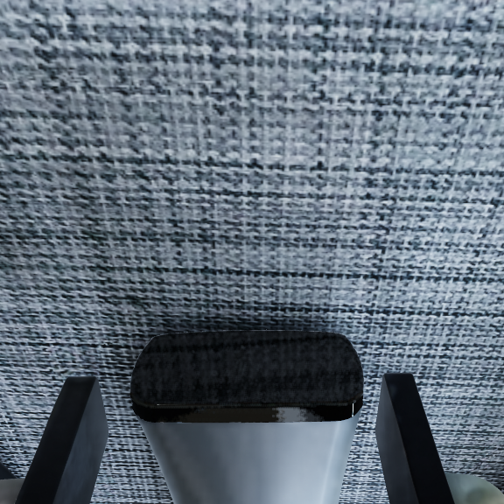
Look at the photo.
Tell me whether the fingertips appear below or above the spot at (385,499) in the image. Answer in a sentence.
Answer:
In the image, the fingertips are above the spot at (385,499).
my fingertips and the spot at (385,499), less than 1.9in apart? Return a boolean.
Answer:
False
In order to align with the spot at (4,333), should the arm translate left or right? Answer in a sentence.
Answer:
From the hand's current position, the spot at (4,333) is to the left.
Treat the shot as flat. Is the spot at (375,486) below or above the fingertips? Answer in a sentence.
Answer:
In the shot, the spot at (375,486) is below the fingertips.
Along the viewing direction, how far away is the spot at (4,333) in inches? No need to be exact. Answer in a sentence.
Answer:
The camera depth at the spot at (4,333) is 6in.
